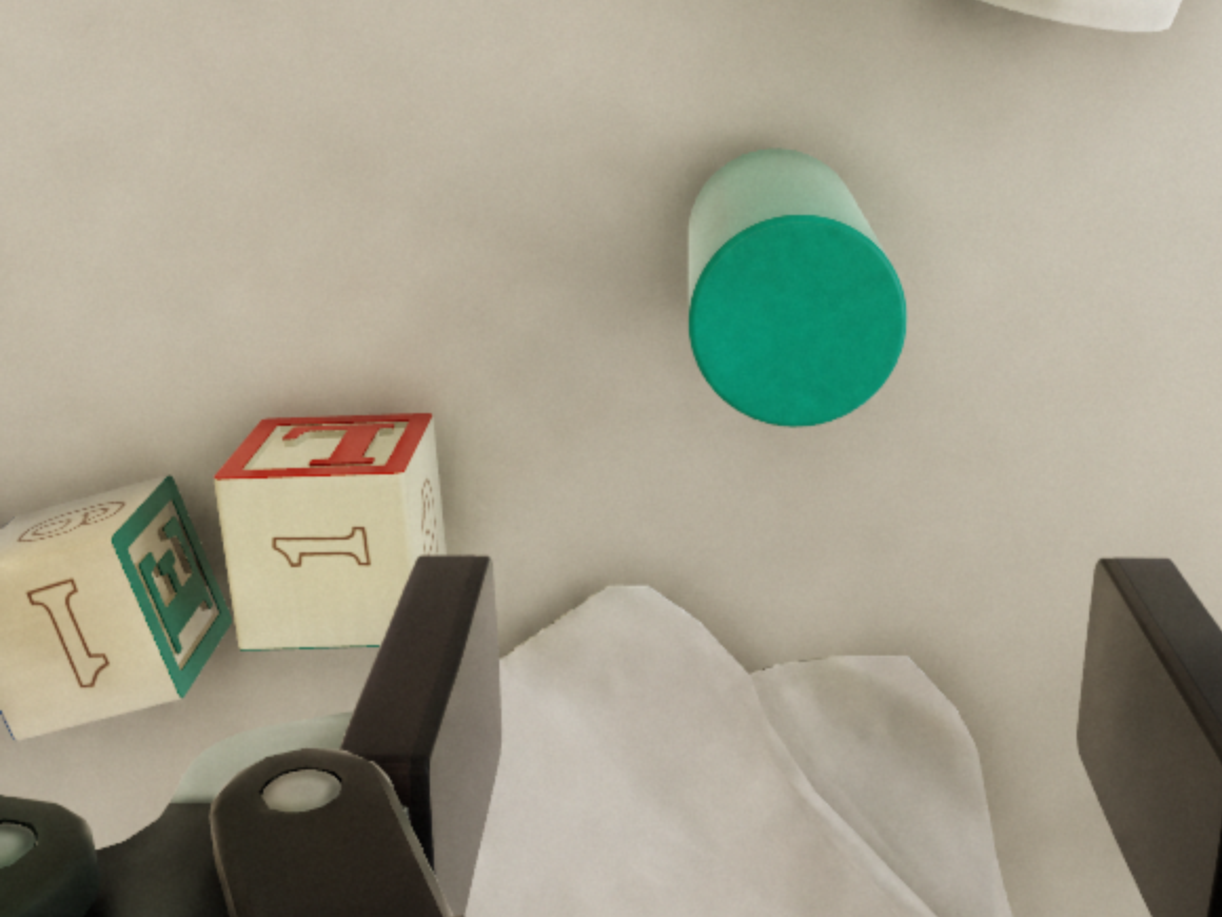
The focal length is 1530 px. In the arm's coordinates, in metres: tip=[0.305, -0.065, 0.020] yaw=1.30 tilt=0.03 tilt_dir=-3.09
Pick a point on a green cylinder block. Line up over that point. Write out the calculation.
Green cylinder block: pixel (824, 344)
Spot straight below the gripper: (744, 333)
Offset right in the image ≈ 0.007 m
Offset up in the image ≈ 0.015 m
Image right, in the arm's axes = (cos(yaw), sin(yaw)) = (cos(1.30), sin(1.30)) = (0.267, 0.964)
Image up, in the arm's axes = (-sin(yaw), cos(yaw)) = (-0.964, 0.267)
Move = offset right * image right + offset up * image up = 0.007 * (0.267, 0.964) + 0.015 * (-0.964, 0.267) = (-0.013, 0.011) m
Target = tip + move = (0.305, -0.065) + (-0.013, 0.011) = (0.292, -0.054) m
Length of the move = sqrt((-0.013)^2 + 0.011^2) = 0.017 m
Lined up to begin with (within 0.02 m)? 0.017 < 0.02, so yes
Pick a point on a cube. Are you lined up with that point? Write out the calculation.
Cube: pixel (308, 555)
Spot straight below the gripper: (744, 333)
Offset right in the image ≈ -0.069 m
Offset up in the image ≈ -0.028 m
Image right, in the arm's axes = (cos(yaw), sin(yaw)) = (cos(1.30), sin(1.30)) = (0.267, 0.964)
Image up, in the arm's axes = (-sin(yaw), cos(yaw)) = (-0.964, 0.267)
Move = offset right * image right + offset up * image up = -0.069 * (0.267, 0.964) + (-0.028) * (-0.964, 0.267) = (0.009, -0.074) m
Target = tip + move = (0.305, -0.065) + (0.009, -0.074) = (0.314, -0.139) m
Length of the move = sqrt(0.009^2 + (-0.074)^2) = 0.075 m
Lined up (within 0.02 m)? 0.075 >= 0.02, so no
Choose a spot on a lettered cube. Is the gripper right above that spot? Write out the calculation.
Lettered cube: pixel (72, 597)
Spot straight below the gripper: (744, 333)
Offset right in the image ≈ -0.107 m
Offset up in the image ≈ -0.036 m
Image right, in the arm's axes = (cos(yaw), sin(yaw)) = (cos(1.30), sin(1.30)) = (0.267, 0.964)
Image up, in the arm's axes = (-sin(yaw), cos(yaw)) = (-0.964, 0.267)
Move = offset right * image right + offset up * image up = -0.107 * (0.267, 0.964) + (-0.036) * (-0.964, 0.267) = (0.006, -0.113) m
Target = tip + move = (0.305, -0.065) + (0.006, -0.113) = (0.311, -0.178) m
Length of the move = sqrt(0.006^2 + (-0.113)^2) = 0.113 m
Lined up (within 0.02 m)? 0.113 >= 0.02, so no
